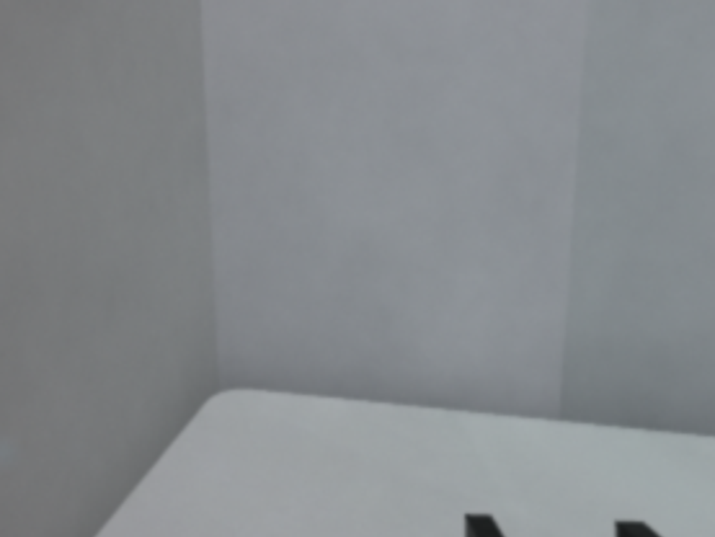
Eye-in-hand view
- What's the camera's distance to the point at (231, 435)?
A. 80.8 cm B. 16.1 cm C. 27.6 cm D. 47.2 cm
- D.
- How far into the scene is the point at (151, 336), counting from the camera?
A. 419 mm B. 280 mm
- A.
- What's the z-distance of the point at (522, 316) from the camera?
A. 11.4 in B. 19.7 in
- B.
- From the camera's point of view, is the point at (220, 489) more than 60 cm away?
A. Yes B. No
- B.
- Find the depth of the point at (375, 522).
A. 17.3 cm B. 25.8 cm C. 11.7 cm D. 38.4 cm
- D.
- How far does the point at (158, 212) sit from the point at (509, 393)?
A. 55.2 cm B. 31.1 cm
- B.
